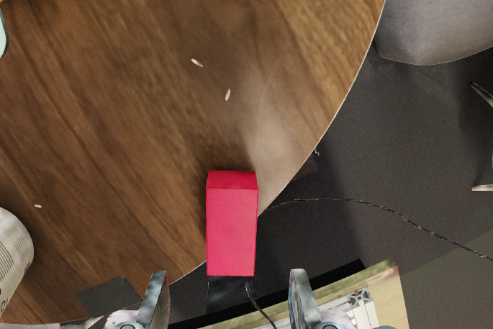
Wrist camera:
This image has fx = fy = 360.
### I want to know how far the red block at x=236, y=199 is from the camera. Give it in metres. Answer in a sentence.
The depth of the red block at x=236, y=199 is 0.196 metres.

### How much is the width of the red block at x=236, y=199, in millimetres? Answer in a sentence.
The red block at x=236, y=199 measures 29 millimetres across.

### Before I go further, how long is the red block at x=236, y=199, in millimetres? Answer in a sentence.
From one end to the other, the red block at x=236, y=199 is roughly 65 millimetres.

